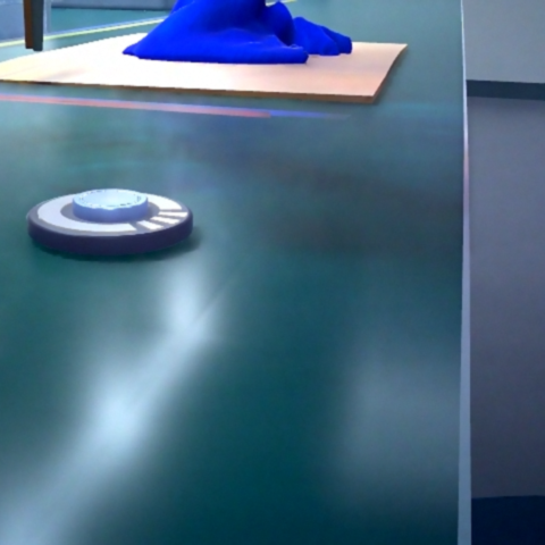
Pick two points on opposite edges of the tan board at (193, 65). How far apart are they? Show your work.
Actual size ≈ 25.2 cm
Endpoints: (14, 58), (390, 73)
Apparent size = sqrt((390 - 14)^2 + (73 - 58)^2) = 376 px
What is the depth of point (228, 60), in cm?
54.7
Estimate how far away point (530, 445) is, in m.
1.551
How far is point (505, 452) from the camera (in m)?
1.528
